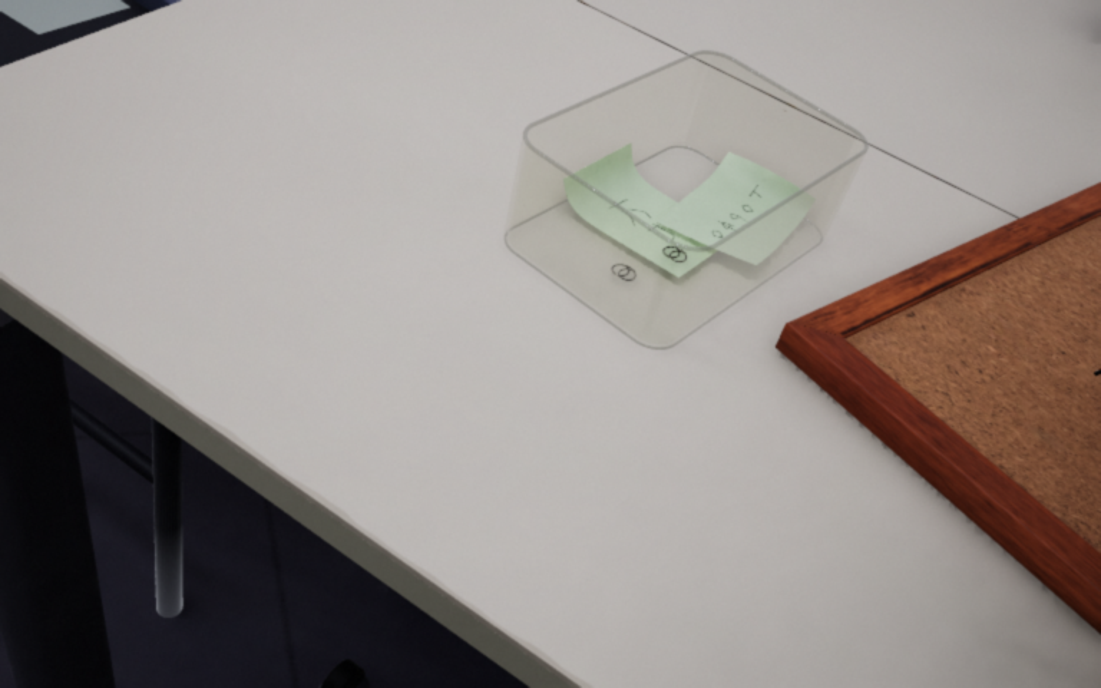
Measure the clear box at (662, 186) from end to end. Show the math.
Real span ≈ 13.5 cm
Edges: (543, 117), (793, 263)
Apparent span = √((793 - 543)² + (263 - 117)²) = 290 px
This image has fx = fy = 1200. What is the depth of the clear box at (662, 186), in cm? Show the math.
Depth = focal length × real span / apparent span = 1200 × 13.5 / 290 = 55.9 cm
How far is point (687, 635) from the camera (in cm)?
39.8
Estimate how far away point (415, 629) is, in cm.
128.2
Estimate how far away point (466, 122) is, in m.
0.601
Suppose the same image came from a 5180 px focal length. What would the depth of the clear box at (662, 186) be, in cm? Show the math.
Depth = focal length × real span / apparent span = 5180 × 13.5 / 290 = 241.1 cm
